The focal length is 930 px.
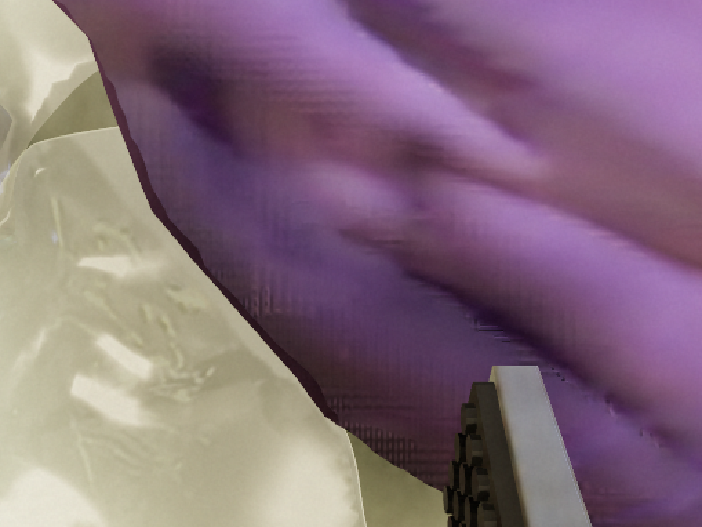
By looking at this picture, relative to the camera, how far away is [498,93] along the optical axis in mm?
149

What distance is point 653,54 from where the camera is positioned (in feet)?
0.452

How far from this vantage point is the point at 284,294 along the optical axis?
16.8cm

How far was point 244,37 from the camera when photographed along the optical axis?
0.151m

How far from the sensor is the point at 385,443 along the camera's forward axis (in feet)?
0.578

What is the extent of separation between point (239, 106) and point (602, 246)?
0.065 metres

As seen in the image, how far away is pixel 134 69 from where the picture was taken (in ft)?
0.534

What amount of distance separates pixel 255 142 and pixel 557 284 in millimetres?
57

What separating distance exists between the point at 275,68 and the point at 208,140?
1.9cm

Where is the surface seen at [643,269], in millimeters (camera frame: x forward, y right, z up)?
(150, 46, -1)

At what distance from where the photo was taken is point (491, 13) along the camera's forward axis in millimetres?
143

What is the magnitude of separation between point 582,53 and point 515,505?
0.080 meters

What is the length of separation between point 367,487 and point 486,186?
0.105 metres

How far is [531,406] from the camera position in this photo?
0.090 meters

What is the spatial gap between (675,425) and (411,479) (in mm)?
88

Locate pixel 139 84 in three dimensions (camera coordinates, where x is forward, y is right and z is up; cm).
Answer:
(16.3, -3.7, 3.1)

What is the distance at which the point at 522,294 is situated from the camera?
15.6 cm

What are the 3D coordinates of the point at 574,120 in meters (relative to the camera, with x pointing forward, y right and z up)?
(0.146, 0.034, 0.022)
